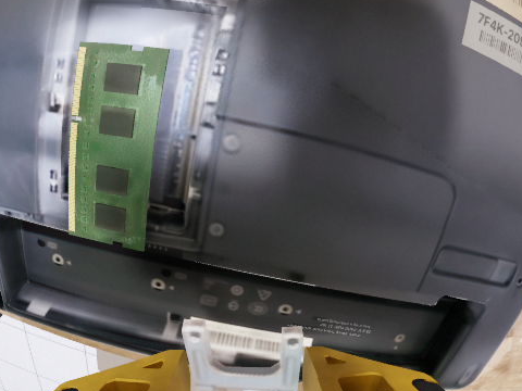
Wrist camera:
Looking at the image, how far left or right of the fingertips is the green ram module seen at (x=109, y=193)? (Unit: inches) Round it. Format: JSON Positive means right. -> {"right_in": -2}
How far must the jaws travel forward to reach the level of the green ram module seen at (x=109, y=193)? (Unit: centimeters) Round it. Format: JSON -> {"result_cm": 3}
